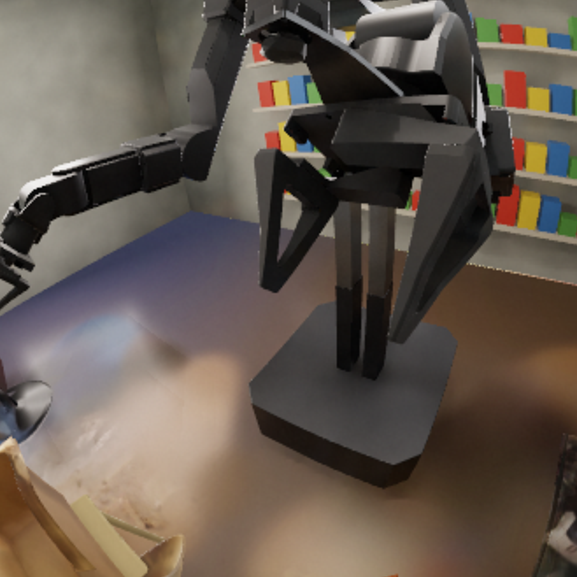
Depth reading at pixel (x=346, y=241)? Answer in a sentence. The range from the camera to pixel (x=346, y=241) is 31.5 inches.
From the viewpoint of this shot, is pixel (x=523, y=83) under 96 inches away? Yes
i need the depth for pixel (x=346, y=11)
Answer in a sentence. Along the camera's viewing axis, pixel (x=346, y=11) is 18.4 inches out.
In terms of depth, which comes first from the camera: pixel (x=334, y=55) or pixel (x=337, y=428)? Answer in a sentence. Depth-wise, of pixel (x=334, y=55) and pixel (x=337, y=428), the nearer is pixel (x=334, y=55).
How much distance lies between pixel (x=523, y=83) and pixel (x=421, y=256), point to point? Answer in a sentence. The distance separating pixel (x=523, y=83) and pixel (x=421, y=256) is roughly 67.3 inches.
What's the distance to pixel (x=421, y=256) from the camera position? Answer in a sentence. Seen from the camera, pixel (x=421, y=256) lies at a depth of 4.5 inches.
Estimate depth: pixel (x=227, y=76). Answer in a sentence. The distance from the camera to pixel (x=227, y=76) is 20.5 inches.
